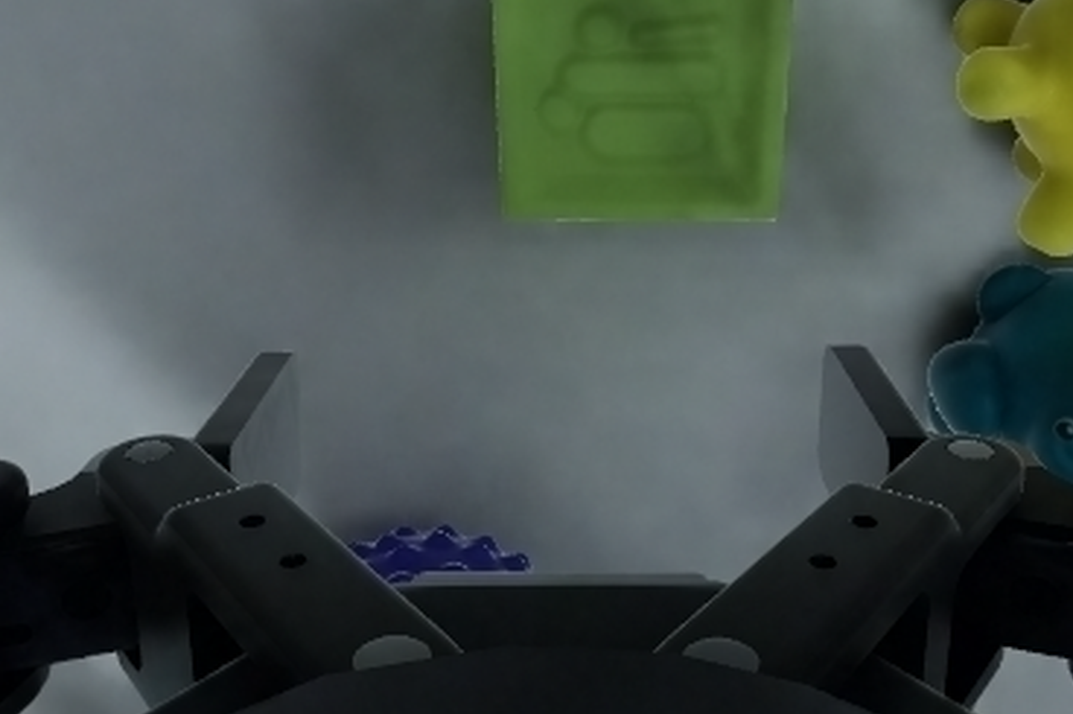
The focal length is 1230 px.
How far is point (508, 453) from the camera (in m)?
0.33
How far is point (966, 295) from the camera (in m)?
0.31
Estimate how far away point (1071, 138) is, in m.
0.24
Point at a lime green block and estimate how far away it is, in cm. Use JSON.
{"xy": [622, 103], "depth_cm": 22.9}
